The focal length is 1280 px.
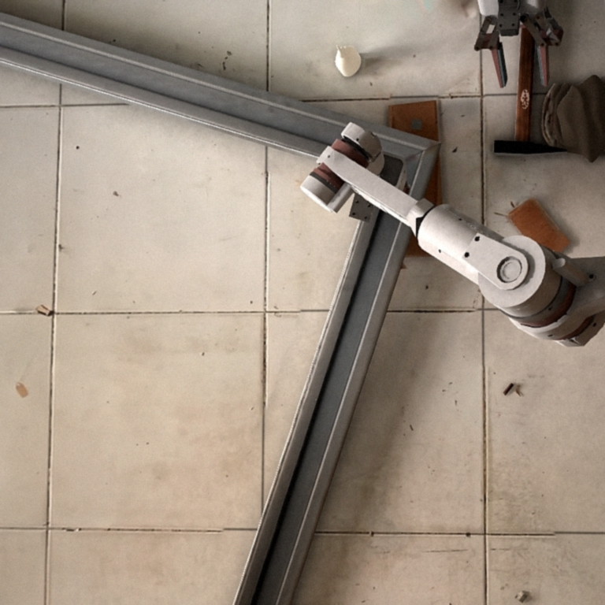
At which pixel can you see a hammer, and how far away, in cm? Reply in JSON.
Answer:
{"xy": [502, 148], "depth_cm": 176.2}

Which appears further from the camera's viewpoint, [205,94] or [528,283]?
[205,94]

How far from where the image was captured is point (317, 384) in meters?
1.720

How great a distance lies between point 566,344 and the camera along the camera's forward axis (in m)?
1.183

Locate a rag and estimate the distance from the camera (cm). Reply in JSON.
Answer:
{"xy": [589, 96], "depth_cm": 176.0}

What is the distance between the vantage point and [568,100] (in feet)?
5.781

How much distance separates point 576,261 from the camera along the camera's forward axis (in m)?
1.130

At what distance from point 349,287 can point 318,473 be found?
0.829ft

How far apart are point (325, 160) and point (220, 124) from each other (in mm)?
408

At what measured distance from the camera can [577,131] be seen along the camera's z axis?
5.758 ft

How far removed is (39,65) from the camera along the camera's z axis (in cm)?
181.3

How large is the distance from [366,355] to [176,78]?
1.551 feet

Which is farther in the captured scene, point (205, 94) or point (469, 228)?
point (205, 94)

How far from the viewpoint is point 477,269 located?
111.8cm

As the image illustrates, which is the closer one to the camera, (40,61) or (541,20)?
(541,20)

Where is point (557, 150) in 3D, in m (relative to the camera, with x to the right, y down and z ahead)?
(0.349, -0.209, 1.753)

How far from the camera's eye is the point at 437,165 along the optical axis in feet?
5.800

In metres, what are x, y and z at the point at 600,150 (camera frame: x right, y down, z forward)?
(0.409, -0.209, 1.754)

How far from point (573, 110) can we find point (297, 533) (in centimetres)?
68.9

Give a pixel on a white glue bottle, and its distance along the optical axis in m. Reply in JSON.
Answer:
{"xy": [348, 54], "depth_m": 1.784}
